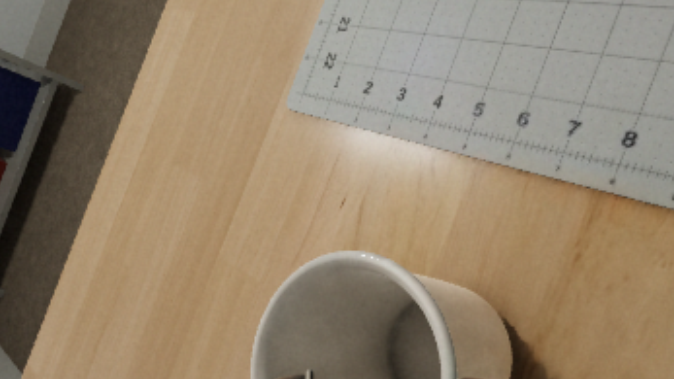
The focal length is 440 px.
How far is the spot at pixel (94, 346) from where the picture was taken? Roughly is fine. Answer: 15 inches
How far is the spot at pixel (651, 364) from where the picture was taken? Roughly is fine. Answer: 6 inches
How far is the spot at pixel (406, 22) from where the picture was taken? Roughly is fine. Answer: 11 inches
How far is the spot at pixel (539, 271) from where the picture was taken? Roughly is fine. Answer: 8 inches
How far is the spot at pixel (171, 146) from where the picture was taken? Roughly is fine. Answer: 15 inches
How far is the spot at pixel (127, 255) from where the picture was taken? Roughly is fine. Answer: 15 inches
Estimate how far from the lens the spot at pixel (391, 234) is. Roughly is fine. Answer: 10 inches
